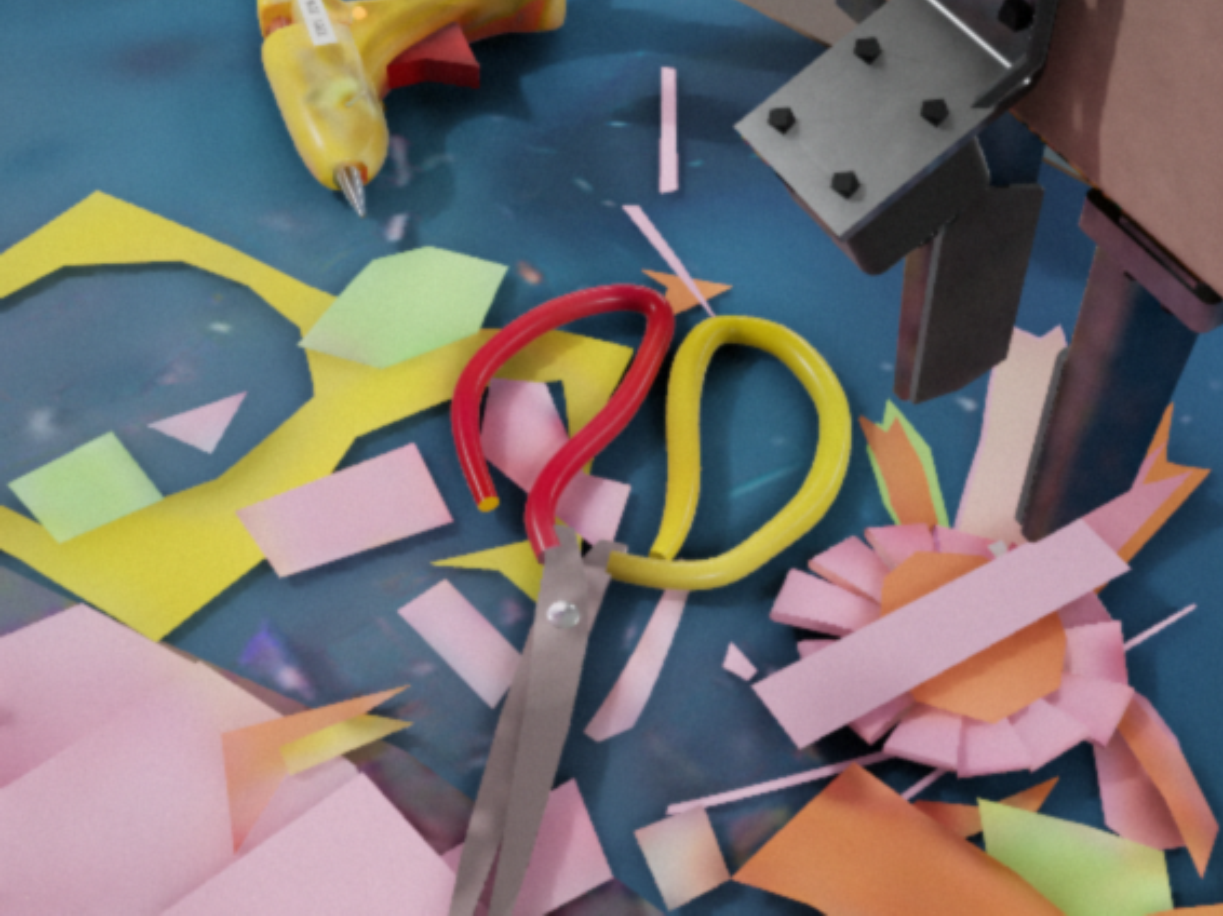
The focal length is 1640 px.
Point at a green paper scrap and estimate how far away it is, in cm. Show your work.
Position in the image: (437, 281)
Opposite edges: (298, 344), (507, 266)
Apparent size = √((507 - 298)² + (344 - 266)²) = 223 px
True size ≈ 6.7 cm
Distance from the camera = focal length × true size / apparent size = 1640 × 6.7 / 223 = 49.3 cm
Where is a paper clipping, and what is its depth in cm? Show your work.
Position in the image: (675, 847)
Opposite edges: (667, 816), (699, 896)
Apparent size = √((699 - 667)² + (896 - 816)²) = 86 px
True size ≈ 2.0 cm
Distance from the camera = focal length × true size / apparent size = 1640 × 2.0 / 86 = 38.1 cm
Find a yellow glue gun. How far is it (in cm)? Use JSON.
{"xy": [301, 33], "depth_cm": 53.2}
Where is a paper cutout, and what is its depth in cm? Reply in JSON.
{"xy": [85, 491], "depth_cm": 42.2}
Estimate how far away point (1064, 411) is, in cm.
28.3
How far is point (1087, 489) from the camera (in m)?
0.308
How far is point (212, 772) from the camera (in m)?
0.369
